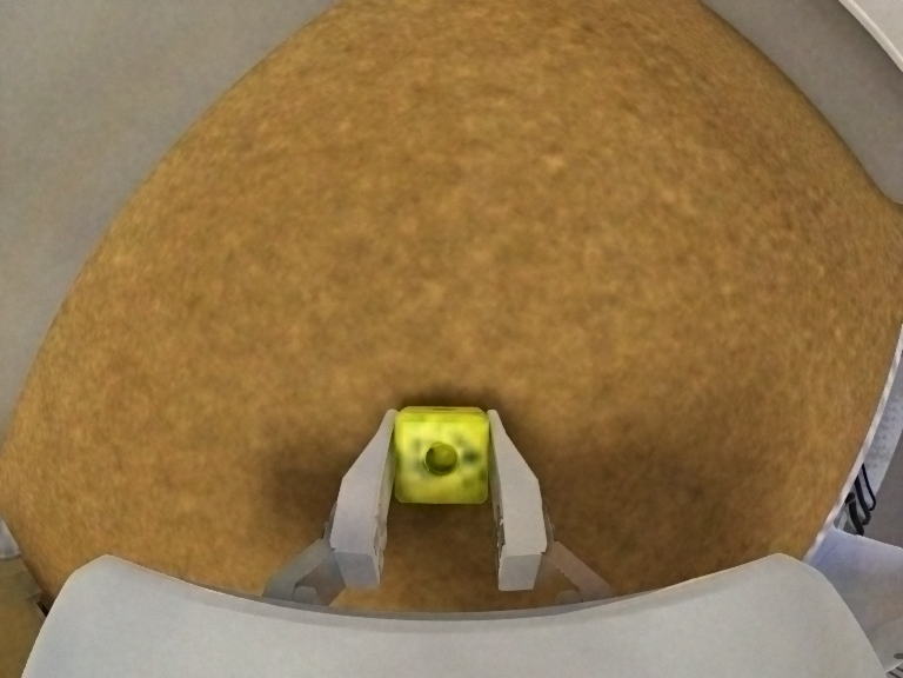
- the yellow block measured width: 3.4cm
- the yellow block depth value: 14.4cm
